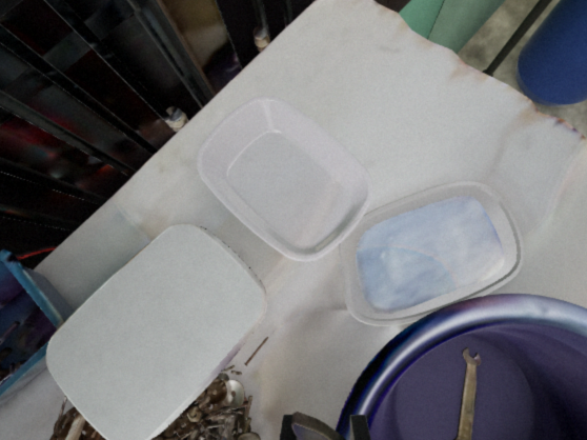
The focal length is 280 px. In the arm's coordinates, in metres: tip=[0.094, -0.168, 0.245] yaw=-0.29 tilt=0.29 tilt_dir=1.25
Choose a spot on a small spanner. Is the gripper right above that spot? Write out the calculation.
Small spanner: pixel (468, 400)
Going straight down, the gripper lands at: (318, 334)
Offset right in the image ≈ 0.180 m
Offset up in the image ≈ -0.075 m
Image right, in the arm's axes = (cos(yaw), sin(yaw)) = (cos(-0.29), sin(-0.29)) = (0.958, -0.286)
Image up, in the arm's axes = (-sin(yaw), cos(yaw)) = (0.286, 0.958)
Move = offset right * image right + offset up * image up = 0.180 * (0.958, -0.286) + (-0.075) * (0.286, 0.958) = (0.151, -0.123) m
Goal = tip + move = (0.094, -0.168) + (0.151, -0.123) = (0.245, -0.291) m
Length of the move = sqrt(0.151^2 + (-0.123)^2) = 0.195 m
Lined up (within 0.02 m)? 0.195 >= 0.02, so no
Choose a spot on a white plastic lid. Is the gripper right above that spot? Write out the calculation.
White plastic lid: pixel (193, 311)
Going straight down, the gripper lands at: (318, 334)
Offset right in the image ≈ -0.130 m
Offset up in the image ≈ 0.035 m
Image right, in the arm's axes = (cos(yaw), sin(yaw)) = (cos(-0.29), sin(-0.29)) = (0.958, -0.286)
Image up, in the arm's axes = (-sin(yaw), cos(yaw)) = (0.286, 0.958)
Move = offset right * image right + offset up * image up = -0.130 * (0.958, -0.286) + 0.035 * (0.286, 0.958) = (-0.115, 0.071) m
Goal = tip + move = (0.094, -0.168) + (-0.115, 0.071) = (-0.021, -0.097) m
Length of the move = sqrt((-0.115)^2 + 0.071^2) = 0.135 m
Lined up (within 0.02 m)? 0.135 >= 0.02, so no
